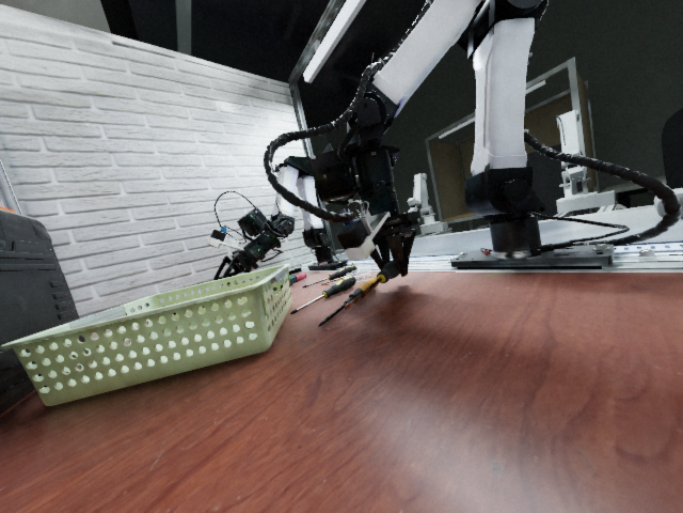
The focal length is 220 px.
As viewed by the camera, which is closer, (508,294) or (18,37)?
(508,294)

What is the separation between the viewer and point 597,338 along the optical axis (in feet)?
0.530

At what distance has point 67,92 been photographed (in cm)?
68.3

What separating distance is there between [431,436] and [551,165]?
6.423 ft

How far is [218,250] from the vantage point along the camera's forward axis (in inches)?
35.95

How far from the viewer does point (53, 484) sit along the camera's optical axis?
144 mm

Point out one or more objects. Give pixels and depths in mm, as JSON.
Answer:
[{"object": "light green bin", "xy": [239, 332], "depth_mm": 255}]

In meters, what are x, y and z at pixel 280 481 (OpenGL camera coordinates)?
(-0.032, -0.118, -0.113)

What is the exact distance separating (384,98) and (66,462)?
49.2cm

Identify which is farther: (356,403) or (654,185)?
(654,185)

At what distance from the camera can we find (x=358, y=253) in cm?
29.1

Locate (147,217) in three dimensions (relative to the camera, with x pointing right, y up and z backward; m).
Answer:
(-0.704, 0.142, -0.785)

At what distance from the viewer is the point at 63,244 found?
0.671 metres

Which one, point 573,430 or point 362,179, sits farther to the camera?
point 362,179

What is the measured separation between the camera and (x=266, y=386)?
19.6 centimetres

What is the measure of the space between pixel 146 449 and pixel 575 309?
37.5cm

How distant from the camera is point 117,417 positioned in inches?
7.95

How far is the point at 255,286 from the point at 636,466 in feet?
0.903
